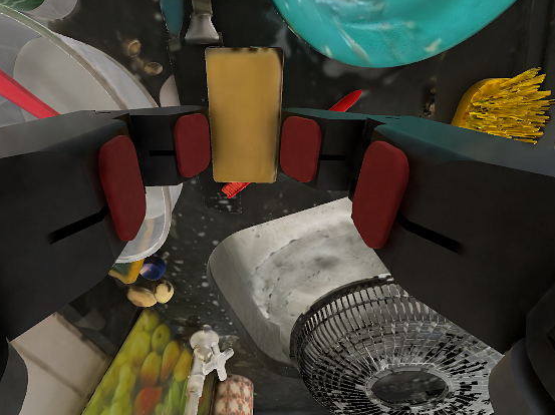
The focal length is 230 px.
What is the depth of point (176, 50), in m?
0.21
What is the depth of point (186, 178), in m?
0.14
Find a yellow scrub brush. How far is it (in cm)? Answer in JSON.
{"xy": [492, 99], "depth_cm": 21.2}
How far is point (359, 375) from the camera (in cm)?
35.7
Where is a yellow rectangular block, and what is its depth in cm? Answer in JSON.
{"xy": [249, 82], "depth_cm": 14.0}
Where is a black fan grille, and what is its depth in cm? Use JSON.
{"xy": [468, 384], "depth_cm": 33.4}
